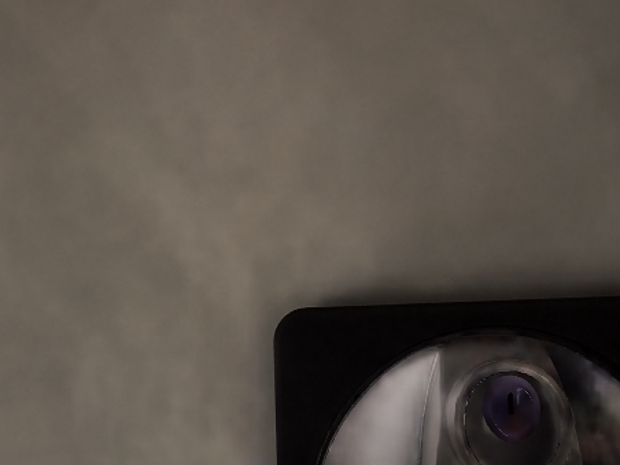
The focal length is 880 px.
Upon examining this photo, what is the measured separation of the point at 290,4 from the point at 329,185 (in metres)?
0.04

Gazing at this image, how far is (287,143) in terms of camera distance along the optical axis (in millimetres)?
189

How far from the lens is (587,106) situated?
189 millimetres

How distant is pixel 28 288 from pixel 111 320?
19 mm

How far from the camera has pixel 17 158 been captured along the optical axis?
19.0 cm

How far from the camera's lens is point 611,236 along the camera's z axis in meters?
0.18

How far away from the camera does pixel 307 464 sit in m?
0.17

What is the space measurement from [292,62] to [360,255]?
0.05 meters

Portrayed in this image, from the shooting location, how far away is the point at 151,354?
180 millimetres

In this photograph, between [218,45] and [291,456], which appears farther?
[218,45]

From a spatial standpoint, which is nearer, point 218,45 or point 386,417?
point 386,417

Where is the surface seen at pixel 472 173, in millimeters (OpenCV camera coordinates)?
(35, -13, 187)

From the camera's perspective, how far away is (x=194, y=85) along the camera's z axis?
19.2 centimetres

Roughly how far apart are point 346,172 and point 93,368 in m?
0.07

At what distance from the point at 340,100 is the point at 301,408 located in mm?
66

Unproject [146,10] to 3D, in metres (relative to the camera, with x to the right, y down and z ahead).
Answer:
(-0.037, -0.050, 0.196)

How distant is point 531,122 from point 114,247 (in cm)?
9.3

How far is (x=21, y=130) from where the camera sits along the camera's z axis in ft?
0.63

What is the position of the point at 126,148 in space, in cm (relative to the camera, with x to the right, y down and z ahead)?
(-3.9, -1.8, 19.0)

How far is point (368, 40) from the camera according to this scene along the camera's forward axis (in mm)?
194
